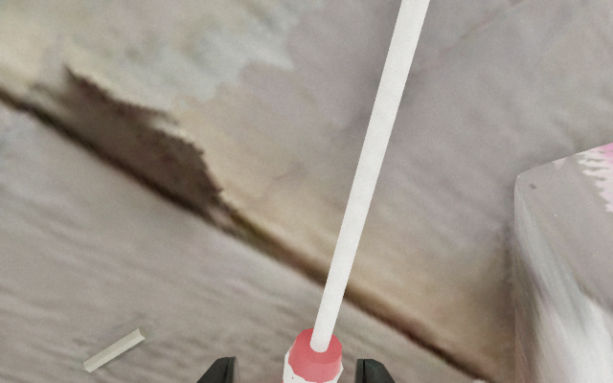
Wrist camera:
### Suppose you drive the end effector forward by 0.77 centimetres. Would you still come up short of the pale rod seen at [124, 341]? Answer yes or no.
Yes.

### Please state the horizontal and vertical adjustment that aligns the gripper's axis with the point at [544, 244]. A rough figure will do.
Right by 5 centimetres and up by 2 centimetres.

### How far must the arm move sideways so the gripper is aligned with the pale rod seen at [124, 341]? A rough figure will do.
Left by 3 centimetres.

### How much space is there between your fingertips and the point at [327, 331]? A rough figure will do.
2 centimetres.

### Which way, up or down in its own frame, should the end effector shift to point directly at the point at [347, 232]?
It's up in the gripper's frame.

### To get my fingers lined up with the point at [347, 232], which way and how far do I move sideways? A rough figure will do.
Right by 1 centimetre.

